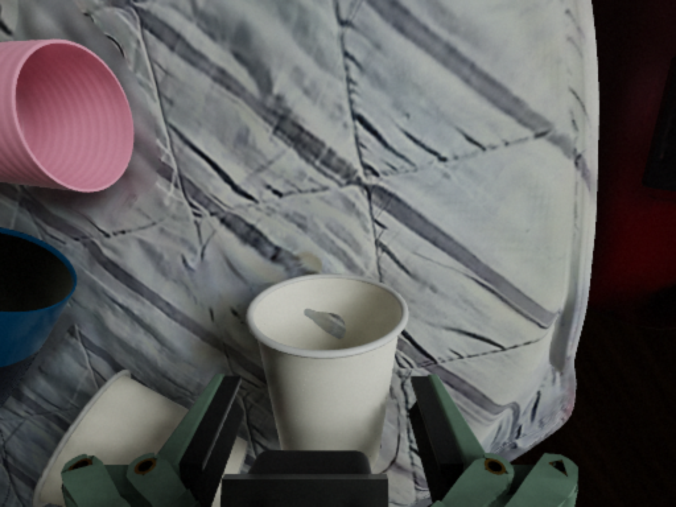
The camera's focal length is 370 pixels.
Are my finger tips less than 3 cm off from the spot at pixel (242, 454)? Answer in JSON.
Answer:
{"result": false}
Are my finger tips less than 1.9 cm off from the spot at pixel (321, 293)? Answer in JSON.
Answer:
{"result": false}
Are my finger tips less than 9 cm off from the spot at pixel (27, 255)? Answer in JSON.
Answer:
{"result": false}
